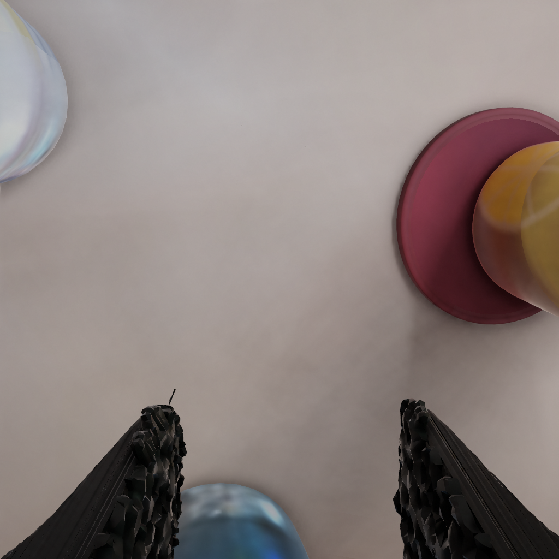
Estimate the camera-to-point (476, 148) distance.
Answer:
26 cm
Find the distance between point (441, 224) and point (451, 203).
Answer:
1 cm
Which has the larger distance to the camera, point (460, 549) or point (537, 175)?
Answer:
Point (537, 175)
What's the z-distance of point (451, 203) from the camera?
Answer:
27 cm
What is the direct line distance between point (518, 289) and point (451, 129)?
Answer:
7 cm
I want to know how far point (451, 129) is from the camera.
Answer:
26 cm
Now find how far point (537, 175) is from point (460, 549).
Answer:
18 cm
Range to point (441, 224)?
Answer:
27 cm
